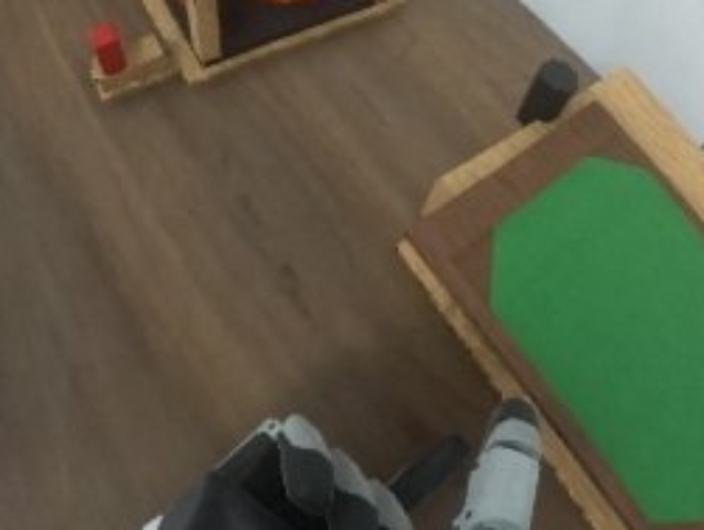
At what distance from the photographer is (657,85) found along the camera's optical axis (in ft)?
1.305

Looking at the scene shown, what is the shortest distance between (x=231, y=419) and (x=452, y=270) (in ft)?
0.424

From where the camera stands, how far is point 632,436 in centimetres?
21.4

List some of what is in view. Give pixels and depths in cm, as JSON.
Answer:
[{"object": "blotter", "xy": [682, 447], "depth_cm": 21.4}]

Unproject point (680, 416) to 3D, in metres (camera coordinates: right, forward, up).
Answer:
(0.142, 0.219, -0.071)

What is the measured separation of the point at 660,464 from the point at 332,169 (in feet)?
0.762

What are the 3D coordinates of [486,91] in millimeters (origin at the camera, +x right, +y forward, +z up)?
(92, 365, 113)

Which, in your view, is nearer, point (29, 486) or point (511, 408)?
point (511, 408)

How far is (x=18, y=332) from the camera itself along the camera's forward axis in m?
0.268

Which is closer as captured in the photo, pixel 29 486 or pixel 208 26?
pixel 29 486

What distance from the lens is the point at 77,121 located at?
31.7 centimetres

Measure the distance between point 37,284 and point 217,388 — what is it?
0.113 metres

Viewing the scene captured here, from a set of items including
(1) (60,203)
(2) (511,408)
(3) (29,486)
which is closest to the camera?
(2) (511,408)

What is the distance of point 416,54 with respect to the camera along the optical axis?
0.369 m

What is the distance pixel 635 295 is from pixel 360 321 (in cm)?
13.7

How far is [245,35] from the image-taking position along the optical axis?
34.0cm

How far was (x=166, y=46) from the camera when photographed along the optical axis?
1.065 feet

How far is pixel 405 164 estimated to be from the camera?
33.6 cm
